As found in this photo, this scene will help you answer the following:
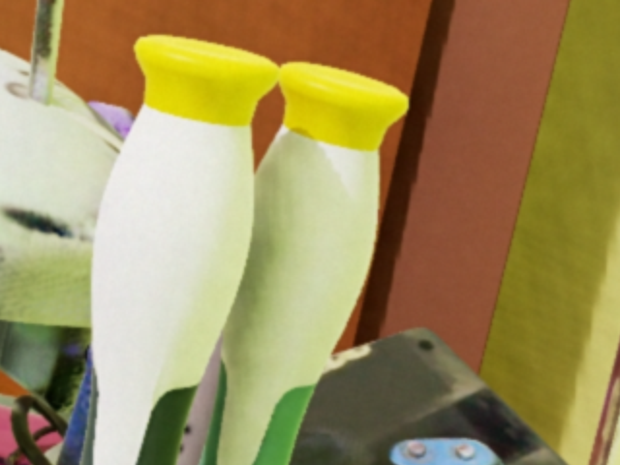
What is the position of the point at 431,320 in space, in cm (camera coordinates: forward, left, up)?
(175.6, -13.1, -9.5)

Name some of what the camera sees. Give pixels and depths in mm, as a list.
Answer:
- green white screwdriver (264, 332): 175 mm

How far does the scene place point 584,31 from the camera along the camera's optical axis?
201.5cm

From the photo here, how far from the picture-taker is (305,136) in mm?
172

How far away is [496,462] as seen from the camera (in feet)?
1.513

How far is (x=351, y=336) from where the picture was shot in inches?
66.62

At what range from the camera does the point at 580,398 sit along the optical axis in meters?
2.085

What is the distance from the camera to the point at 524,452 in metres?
0.471

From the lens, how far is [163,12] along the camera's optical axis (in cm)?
148.9

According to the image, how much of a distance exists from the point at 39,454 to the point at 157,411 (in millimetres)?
313

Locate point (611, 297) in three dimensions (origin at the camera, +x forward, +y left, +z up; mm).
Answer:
(2067, -386, -83)

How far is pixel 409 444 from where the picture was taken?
46.1 cm

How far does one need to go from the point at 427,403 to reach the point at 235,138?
334 mm

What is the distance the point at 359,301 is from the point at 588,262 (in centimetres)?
48.0
